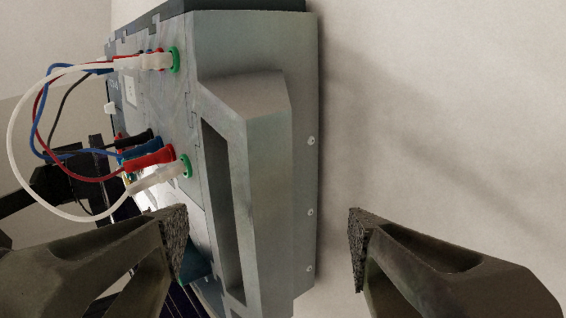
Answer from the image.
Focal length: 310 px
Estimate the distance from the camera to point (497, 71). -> about 0.100 m
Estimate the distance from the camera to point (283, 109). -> about 0.113 m
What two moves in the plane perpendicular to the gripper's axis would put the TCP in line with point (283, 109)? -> right: 0.006 m; up: 0.038 m
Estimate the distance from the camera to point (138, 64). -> about 0.129 m
